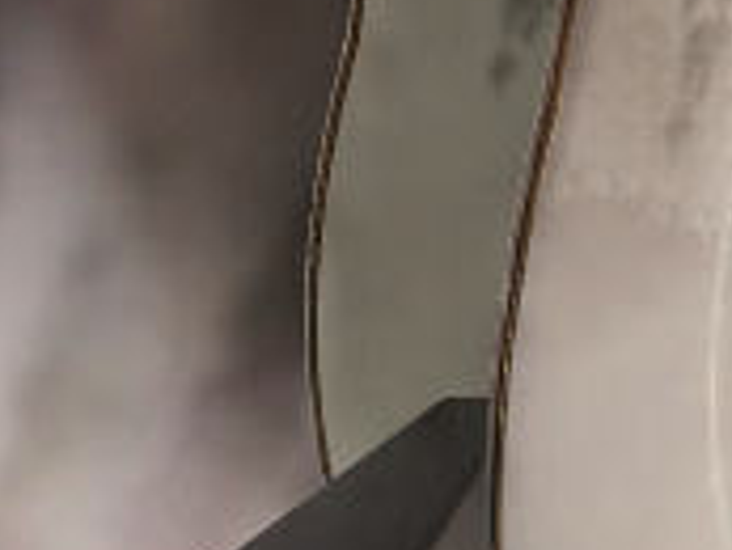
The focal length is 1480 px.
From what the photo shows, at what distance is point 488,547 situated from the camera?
0.10 meters

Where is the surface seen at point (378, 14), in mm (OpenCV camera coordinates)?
(1, -20, 113)

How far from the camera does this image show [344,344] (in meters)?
0.12

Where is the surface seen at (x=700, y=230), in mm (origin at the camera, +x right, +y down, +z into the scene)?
(25, -3, 109)

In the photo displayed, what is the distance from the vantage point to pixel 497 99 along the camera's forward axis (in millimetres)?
126

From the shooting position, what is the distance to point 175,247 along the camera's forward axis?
0.14m

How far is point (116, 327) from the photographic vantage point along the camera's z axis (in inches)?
5.40

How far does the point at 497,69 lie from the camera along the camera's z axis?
125 mm

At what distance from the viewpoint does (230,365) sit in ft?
0.47

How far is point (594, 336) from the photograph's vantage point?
9.9 centimetres

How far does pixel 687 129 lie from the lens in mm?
103

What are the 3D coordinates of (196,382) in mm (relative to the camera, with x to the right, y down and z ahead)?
(-16, 10, 143)
